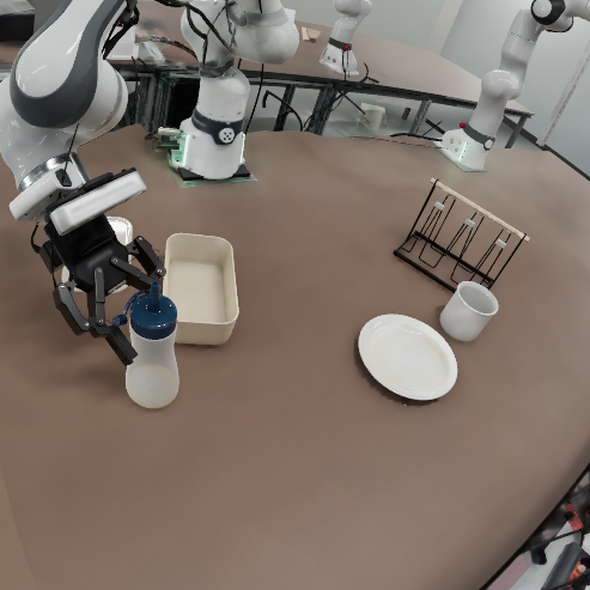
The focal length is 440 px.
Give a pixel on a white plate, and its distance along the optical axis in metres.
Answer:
[391,344], 0.760 metres

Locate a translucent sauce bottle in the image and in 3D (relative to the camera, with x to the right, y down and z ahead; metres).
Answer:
(156, 369), at (-0.168, 0.092, 0.515)

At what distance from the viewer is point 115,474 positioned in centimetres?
49.0

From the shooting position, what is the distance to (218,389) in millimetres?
620

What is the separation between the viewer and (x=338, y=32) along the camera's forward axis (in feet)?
6.118

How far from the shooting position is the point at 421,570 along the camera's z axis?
1.589 feet

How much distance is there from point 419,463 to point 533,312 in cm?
55.2

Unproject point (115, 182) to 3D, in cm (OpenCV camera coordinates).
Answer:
(-19.5, -11.3, 43.7)

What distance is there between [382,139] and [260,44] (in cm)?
78.3

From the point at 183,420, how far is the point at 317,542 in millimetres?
233

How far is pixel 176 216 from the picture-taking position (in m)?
0.862

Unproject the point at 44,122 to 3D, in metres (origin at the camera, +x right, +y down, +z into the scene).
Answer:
(-0.251, -0.155, 0.362)

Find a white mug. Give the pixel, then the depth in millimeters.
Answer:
(464, 305), 769 millimeters

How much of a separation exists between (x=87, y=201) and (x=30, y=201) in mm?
64

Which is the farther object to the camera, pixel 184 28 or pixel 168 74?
pixel 168 74

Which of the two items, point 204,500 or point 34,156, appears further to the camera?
point 204,500

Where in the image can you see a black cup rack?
(455, 273)

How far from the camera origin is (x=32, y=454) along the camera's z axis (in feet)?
1.537

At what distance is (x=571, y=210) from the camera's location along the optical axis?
1.536 m

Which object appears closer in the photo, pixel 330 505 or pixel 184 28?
pixel 330 505

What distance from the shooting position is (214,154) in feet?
3.094
